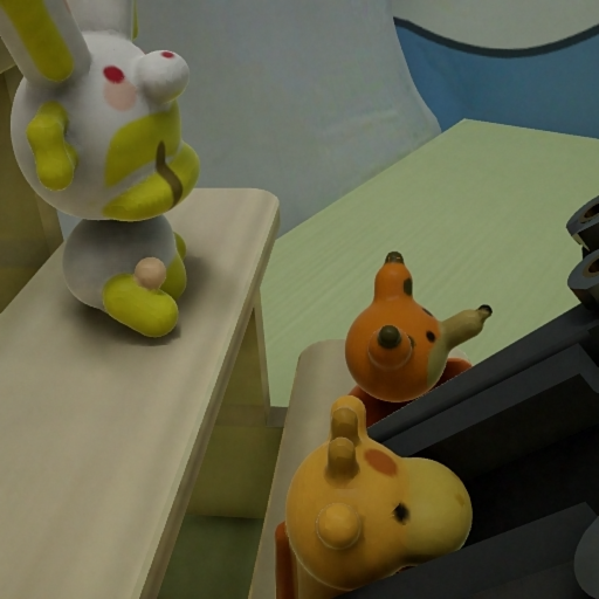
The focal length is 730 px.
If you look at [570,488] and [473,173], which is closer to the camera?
[570,488]

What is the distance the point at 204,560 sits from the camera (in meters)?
0.217

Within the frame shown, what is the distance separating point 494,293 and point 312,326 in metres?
0.087

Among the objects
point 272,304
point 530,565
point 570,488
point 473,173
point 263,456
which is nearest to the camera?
point 530,565

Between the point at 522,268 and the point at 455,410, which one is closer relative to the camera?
the point at 455,410

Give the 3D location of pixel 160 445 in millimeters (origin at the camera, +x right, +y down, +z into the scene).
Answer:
(-22, 23, 118)

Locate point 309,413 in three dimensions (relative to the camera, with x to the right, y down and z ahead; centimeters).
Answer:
(0.3, 3.1, 20.1)

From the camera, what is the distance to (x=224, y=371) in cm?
13.8

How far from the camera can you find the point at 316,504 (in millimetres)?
92

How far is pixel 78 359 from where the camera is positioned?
0.139 m

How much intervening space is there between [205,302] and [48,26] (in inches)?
2.47

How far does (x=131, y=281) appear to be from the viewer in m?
0.139

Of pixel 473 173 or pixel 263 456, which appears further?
pixel 473 173

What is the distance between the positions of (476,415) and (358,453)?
19mm

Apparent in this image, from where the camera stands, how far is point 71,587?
9.5cm

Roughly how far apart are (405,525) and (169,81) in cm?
8.5

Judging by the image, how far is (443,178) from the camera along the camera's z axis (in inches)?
18.05

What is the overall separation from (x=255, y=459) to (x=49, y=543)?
117mm

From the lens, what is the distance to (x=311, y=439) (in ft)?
0.629

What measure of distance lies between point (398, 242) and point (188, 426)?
27.9cm

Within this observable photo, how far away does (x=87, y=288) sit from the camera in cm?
14.3

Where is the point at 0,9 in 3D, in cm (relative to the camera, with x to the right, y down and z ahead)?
(-4.5, -4.3, 11.0)

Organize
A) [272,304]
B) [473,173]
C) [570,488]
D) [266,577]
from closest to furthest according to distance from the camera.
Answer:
[570,488], [266,577], [272,304], [473,173]
